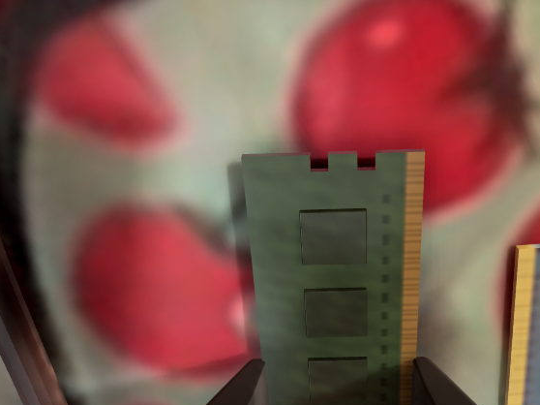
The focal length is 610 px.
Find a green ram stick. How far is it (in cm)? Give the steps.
Position in the image: (357, 313)
Opposite edges: (257, 311), (417, 306)
Span in the image = √((417 − 257)² + (311 − 306)²) = 160 px
Actual span ≈ 2.7 cm
Depth = focal length × actual span ÷ span in the image = 610 × 2.7 ÷ 160 = 10.3 cm
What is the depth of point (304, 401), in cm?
11.2
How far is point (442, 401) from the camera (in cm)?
8.7
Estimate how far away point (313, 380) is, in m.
0.11
